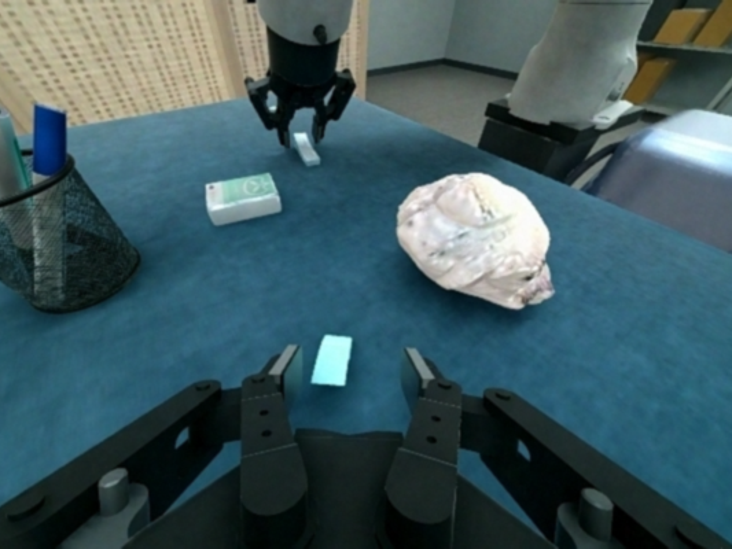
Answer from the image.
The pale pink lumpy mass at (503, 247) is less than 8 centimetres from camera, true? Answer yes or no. no
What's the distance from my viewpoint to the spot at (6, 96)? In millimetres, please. 522 millimetres
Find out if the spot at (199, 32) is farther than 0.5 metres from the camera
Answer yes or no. yes
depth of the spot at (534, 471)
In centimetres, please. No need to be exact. 8 centimetres
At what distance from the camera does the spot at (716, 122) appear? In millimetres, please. 455 millimetres
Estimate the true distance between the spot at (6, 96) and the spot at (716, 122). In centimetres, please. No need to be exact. 132 centimetres
